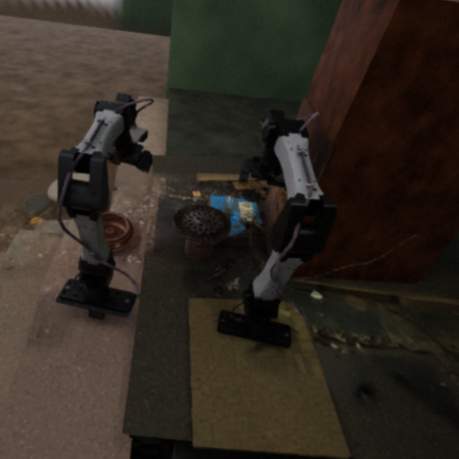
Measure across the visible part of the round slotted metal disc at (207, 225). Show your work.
Actual span ~ 19.2 cm
Opposite edges: (173, 225), (231, 225)
Span in pixels = 231 - 173 = 58 px
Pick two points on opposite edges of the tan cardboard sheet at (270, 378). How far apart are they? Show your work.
Actual span ~ 33.7 cm
Opposite edges: (191, 378), (324, 378)
Span in pixels = 324 - 191 = 133 px
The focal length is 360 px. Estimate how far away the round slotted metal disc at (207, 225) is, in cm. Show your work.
Distance = focal length * actual span / span in pixels = 360 * 19.2 / 58 = 119.2 cm
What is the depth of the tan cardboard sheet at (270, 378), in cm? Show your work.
Distance = focal length * actual span / span in pixels = 360 * 33.7 / 133 = 91.2 cm
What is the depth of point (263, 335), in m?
0.95
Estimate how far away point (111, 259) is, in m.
0.97
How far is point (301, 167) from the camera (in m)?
0.72
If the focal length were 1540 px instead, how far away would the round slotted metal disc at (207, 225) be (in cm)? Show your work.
Distance = focal length * actual span / span in pixels = 1540 * 19.2 / 58 = 509.8 cm
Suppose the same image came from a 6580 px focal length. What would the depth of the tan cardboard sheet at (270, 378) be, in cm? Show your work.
Distance = focal length * actual span / span in pixels = 6580 * 33.7 / 133 = 1667.3 cm
